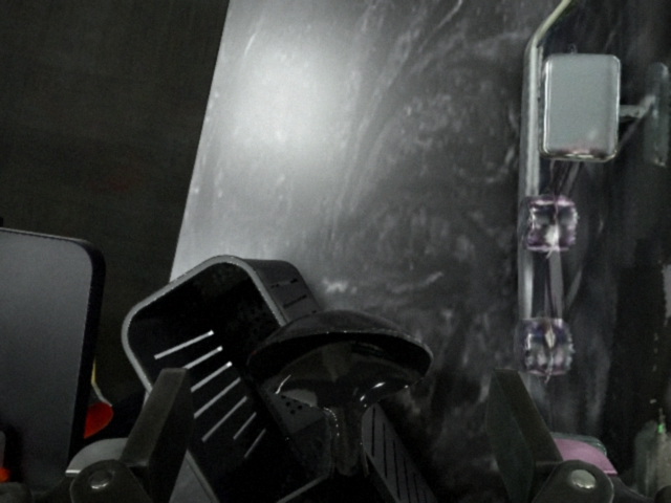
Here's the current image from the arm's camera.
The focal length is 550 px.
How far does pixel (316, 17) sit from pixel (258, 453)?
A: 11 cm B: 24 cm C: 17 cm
B
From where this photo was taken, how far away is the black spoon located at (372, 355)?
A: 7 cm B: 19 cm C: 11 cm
B
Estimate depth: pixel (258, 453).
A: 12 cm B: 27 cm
B
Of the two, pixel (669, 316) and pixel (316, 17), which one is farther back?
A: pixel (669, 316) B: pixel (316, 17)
B
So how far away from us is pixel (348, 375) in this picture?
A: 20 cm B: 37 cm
A
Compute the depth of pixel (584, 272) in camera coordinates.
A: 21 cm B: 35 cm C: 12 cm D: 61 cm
A
